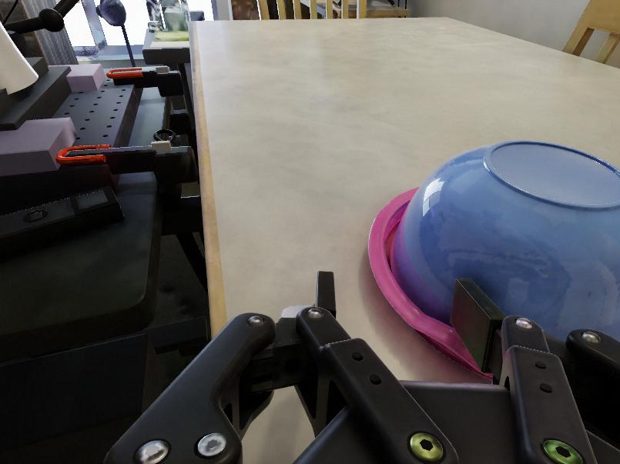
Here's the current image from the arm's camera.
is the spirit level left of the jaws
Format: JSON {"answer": true}
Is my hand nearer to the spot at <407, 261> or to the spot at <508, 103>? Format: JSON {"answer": "spot at <407, 261>"}
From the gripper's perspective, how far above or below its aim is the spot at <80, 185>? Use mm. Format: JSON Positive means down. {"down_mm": -21}
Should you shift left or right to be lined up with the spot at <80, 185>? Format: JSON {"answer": "left"}
